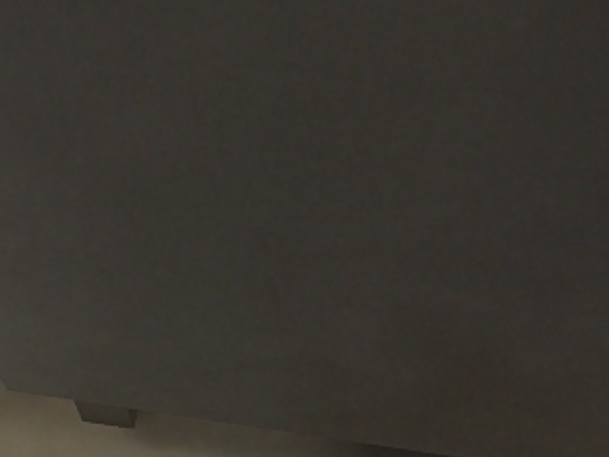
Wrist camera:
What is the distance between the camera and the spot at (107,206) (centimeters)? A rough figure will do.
34 centimeters.
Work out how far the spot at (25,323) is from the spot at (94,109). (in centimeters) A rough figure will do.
19 centimeters.
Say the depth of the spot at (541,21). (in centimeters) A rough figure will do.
24 centimeters.
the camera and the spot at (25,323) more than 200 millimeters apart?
Yes.
